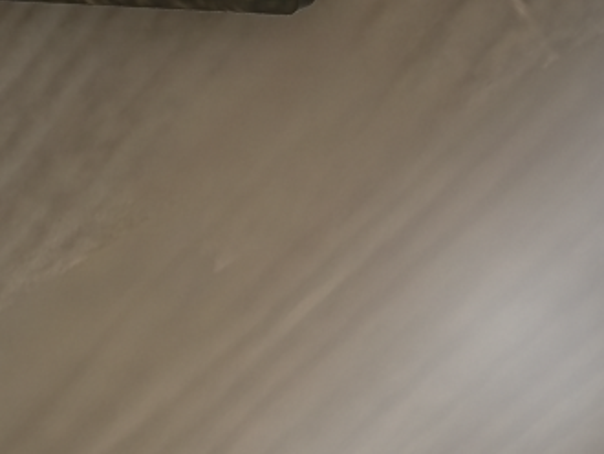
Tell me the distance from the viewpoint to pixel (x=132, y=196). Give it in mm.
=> approximately 212 mm
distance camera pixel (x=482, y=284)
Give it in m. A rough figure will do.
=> approximately 0.20 m
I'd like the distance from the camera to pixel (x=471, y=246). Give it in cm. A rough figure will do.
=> approximately 20 cm
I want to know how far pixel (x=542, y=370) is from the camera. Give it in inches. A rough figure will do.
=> approximately 8 in
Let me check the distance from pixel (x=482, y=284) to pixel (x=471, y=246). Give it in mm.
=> approximately 7 mm
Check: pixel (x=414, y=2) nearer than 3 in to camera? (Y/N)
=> N
